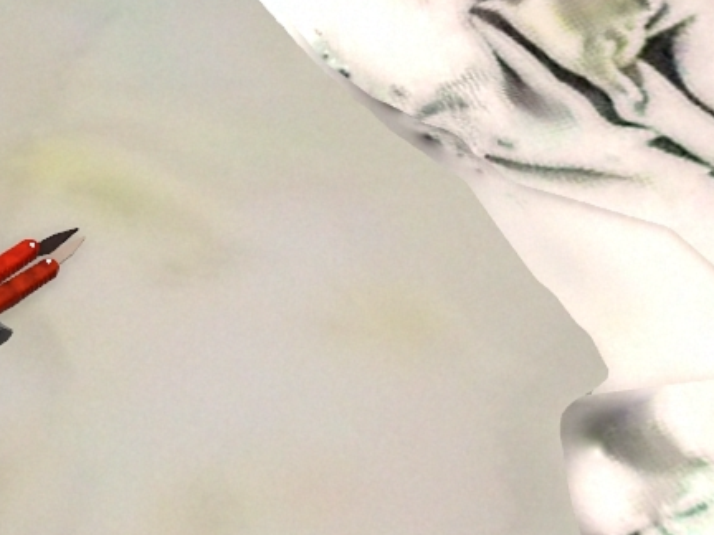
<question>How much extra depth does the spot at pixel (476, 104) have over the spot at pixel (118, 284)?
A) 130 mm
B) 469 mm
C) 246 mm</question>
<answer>C</answer>
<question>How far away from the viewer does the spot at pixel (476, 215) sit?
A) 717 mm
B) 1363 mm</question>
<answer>A</answer>
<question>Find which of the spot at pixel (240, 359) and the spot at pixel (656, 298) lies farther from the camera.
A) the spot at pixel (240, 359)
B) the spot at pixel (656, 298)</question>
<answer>B</answer>
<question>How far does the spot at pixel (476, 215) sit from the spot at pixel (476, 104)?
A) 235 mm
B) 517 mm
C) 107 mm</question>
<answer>C</answer>
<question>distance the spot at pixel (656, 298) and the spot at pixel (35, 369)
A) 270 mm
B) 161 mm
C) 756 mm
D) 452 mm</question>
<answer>D</answer>
